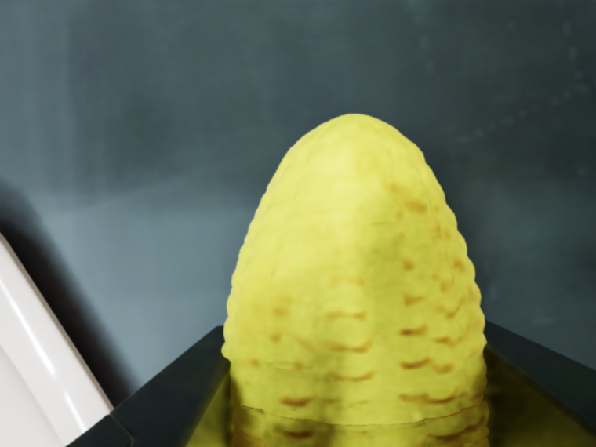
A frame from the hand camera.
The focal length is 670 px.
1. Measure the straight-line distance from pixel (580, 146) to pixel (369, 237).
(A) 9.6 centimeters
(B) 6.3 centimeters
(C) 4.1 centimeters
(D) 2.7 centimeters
(A) 9.6 centimeters
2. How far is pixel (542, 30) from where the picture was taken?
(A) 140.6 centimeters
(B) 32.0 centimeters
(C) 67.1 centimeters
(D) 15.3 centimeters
(D) 15.3 centimeters
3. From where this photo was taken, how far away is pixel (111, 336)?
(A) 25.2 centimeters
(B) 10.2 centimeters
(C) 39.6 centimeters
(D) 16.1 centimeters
(D) 16.1 centimeters
